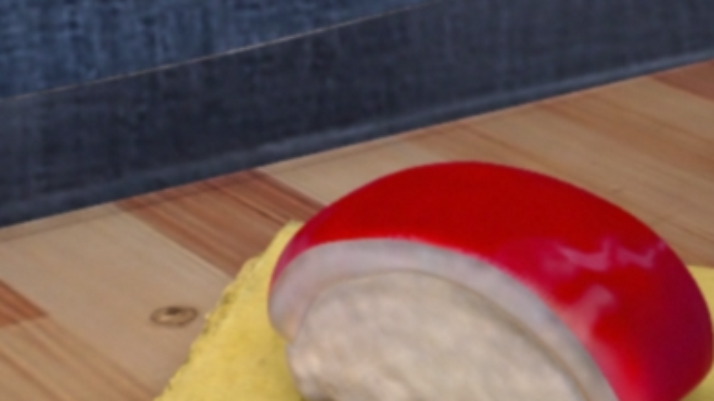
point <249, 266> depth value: 39.1 cm.
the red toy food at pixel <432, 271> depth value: 31.0 cm.
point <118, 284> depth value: 39.5 cm.
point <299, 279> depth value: 32.3 cm.
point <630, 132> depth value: 45.9 cm.
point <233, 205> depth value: 42.8 cm.
